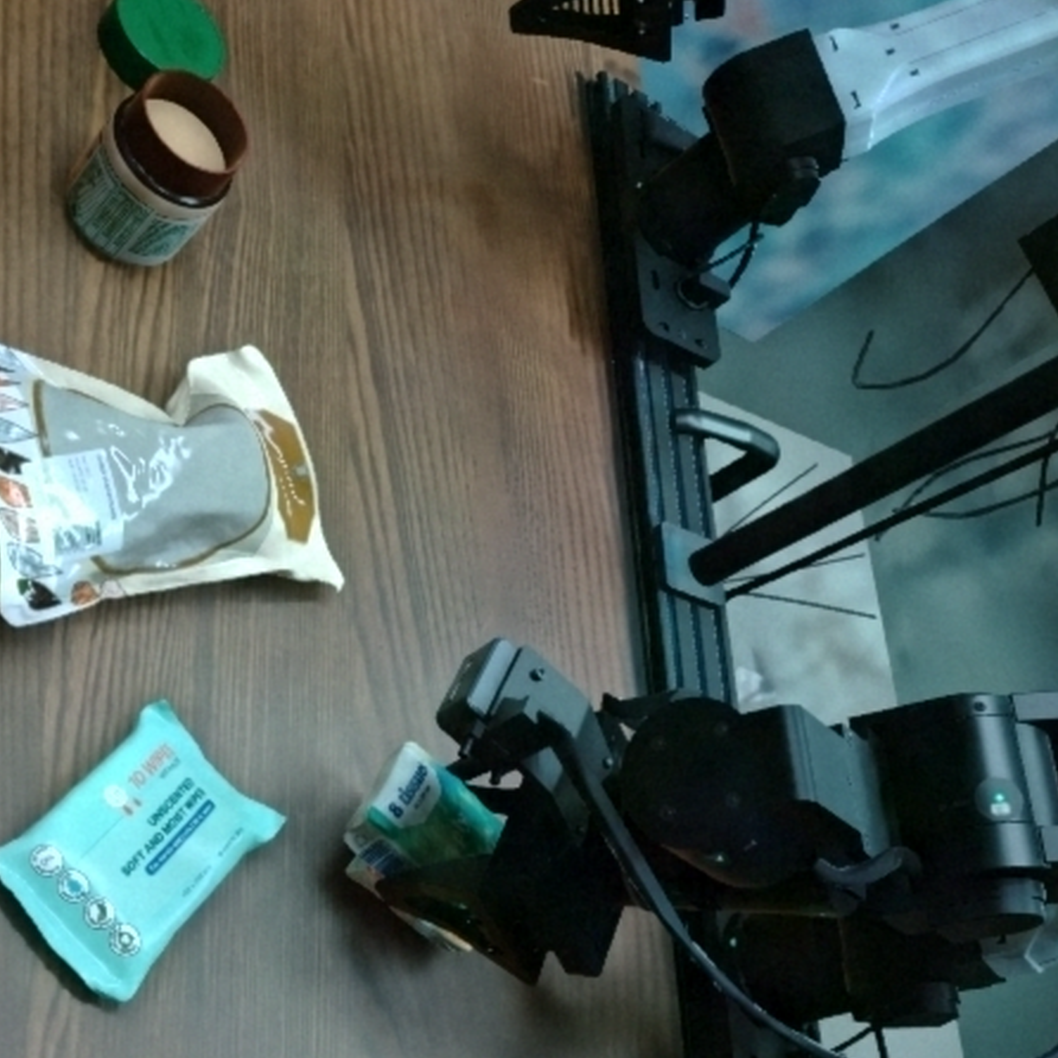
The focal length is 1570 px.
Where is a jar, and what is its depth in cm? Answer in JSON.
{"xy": [171, 155], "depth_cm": 74.1}
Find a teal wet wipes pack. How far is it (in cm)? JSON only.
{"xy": [88, 886], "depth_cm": 64.4}
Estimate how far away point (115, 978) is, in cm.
64.4
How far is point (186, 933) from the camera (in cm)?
68.7
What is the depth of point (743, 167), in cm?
93.2
